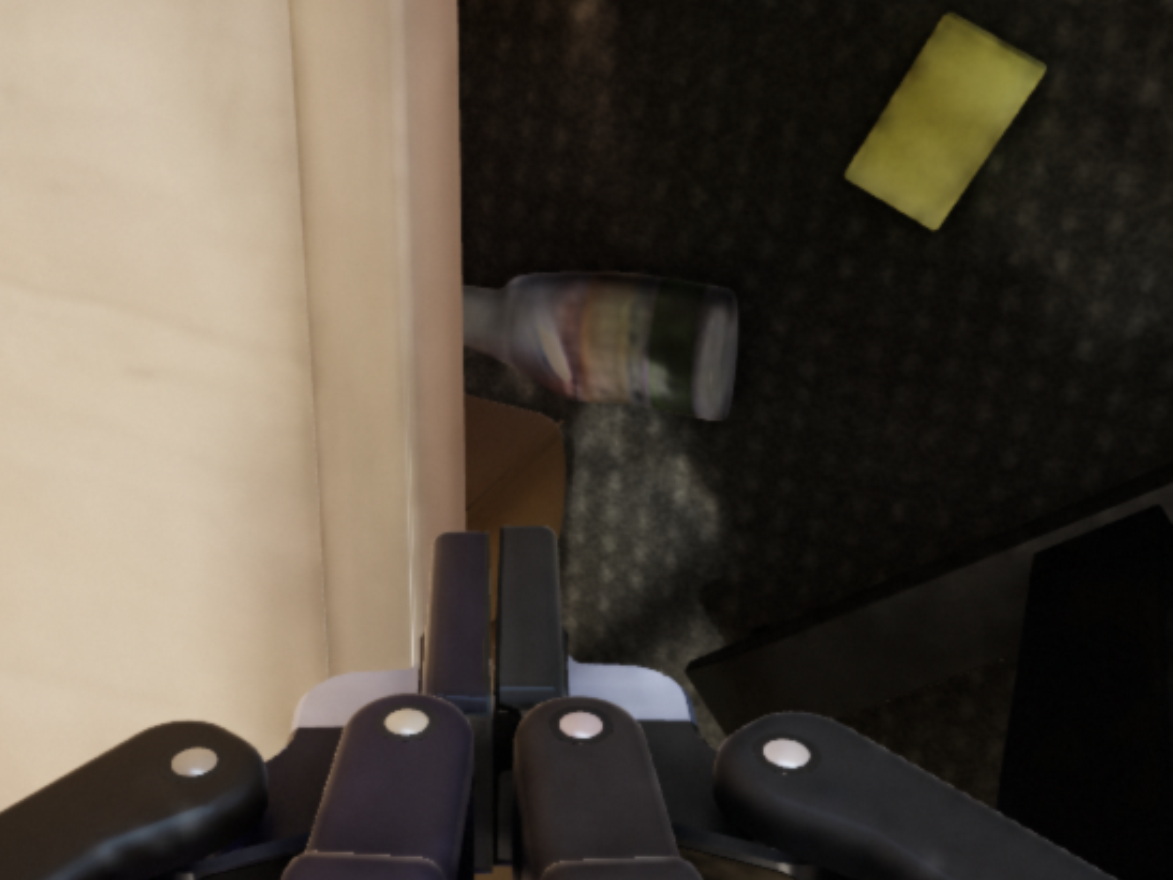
I'd like to know the width of the yellow sponge.
(A) 4.6 centimeters
(B) 14.5 centimeters
(C) 6.7 centimeters
(D) 9.9 centimeters
(C)
distance camera the yellow sponge
(A) 80.6 centimeters
(B) 531.0 centimeters
(C) 283.3 centimeters
(D) 151.1 centimeters
(A)
